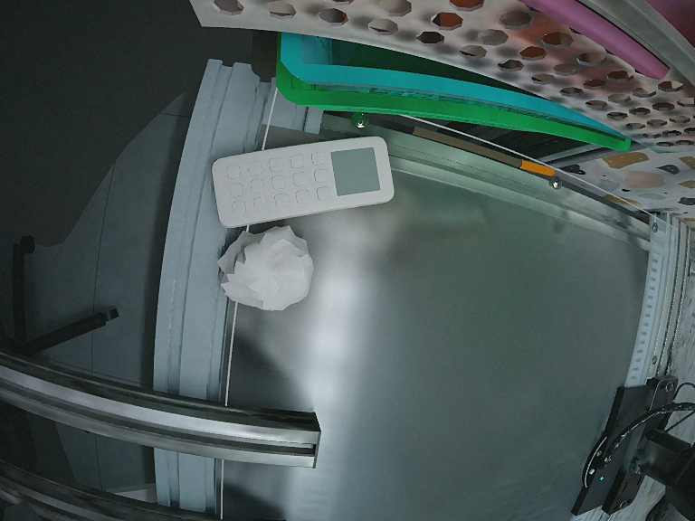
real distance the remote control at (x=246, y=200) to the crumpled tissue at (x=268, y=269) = 4.4 cm
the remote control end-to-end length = 11.0 cm
